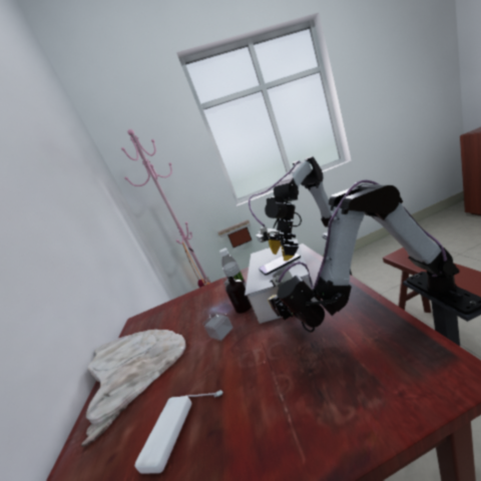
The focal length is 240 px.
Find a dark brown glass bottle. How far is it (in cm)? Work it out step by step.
Location: (236, 290)
Edge pixels: (229, 276), (245, 311)
Span in pixels = sqrt((245 - 229)^2 + (311 - 276)^2) = 38 px
Actual span ≈ 14.9 cm
Depth = focal length * actual span / span in pixels = 240 * 14.9 / 38 = 94.1 cm
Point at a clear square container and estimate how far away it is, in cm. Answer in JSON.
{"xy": [222, 325], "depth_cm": 83.2}
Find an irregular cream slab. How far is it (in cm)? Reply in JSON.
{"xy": [146, 358], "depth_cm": 84.2}
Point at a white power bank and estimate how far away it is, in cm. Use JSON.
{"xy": [160, 440], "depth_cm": 53.6}
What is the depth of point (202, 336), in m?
0.890
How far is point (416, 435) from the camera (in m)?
0.420
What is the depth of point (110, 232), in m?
1.482
